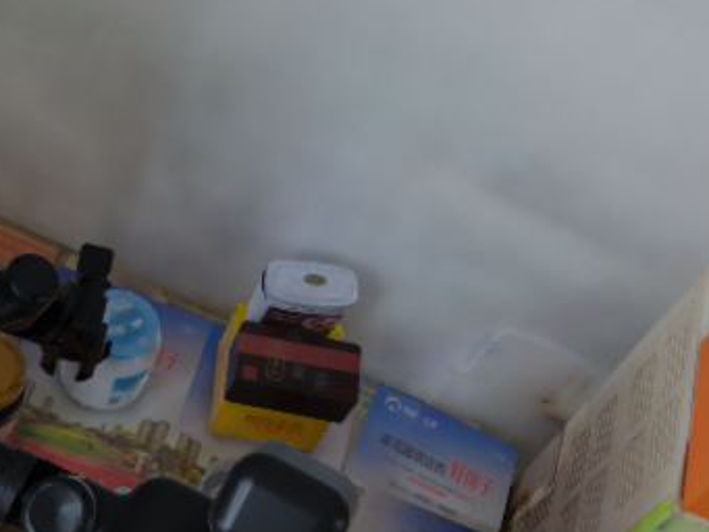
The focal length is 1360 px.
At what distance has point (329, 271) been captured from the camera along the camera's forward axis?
85.71 inches

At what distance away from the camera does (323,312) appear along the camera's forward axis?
2.168 metres

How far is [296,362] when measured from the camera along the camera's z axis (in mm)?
2151

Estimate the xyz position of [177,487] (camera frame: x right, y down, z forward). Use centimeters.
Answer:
(-21.1, 26.4, 162.4)

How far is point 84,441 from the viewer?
7.135 feet

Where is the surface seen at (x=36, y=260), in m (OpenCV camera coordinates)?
(-0.419, -0.007, 1.789)

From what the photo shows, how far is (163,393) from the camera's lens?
7.458 feet

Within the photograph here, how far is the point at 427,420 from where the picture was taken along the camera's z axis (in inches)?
95.09

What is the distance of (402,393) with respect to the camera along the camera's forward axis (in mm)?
2432

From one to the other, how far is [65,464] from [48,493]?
585 millimetres

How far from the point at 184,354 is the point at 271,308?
0.824 ft

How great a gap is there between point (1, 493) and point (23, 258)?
34.2cm

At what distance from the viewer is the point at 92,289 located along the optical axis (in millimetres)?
1853

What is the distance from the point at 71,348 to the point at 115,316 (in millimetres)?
272

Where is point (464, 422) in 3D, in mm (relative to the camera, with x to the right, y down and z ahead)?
(198, 282, 2439)

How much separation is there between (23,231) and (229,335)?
42.3cm

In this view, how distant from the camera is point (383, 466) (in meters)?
2.330
